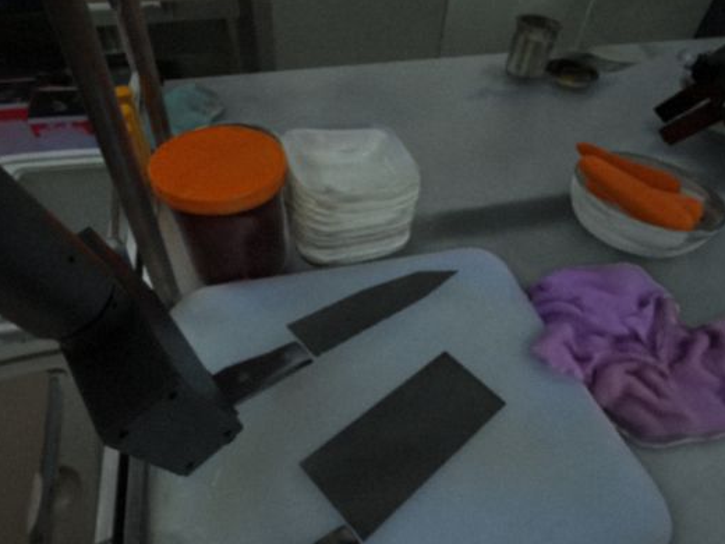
Input: Can you estimate how far the cleaver knife at (360, 483) is from the small white bowl at (332, 151)?
Output: 38.5 cm
Input: Find the distance between the orange carrot at (603, 177) and the camera.
Output: 62.1 cm
Input: How much distance separates the camera from the small white bowl at (332, 151)?
Output: 58.0 cm
Input: Which is nearer in depth, the cleaver knife at (360, 483) or the metal cup at (519, 62)?
Output: the cleaver knife
Input: Between the purple cloth at (647, 349) and the surface at (529, 201), which is at greater depth?
Output: the surface at (529, 201)
Input: Give an estimate of the distance between the metal cup at (519, 62) and the orange carrot at (603, 177).
Output: 50.5 cm
Input: Can you tell how far the orange lidded jar at (262, 235) is from the camera?
Output: 50.1 cm
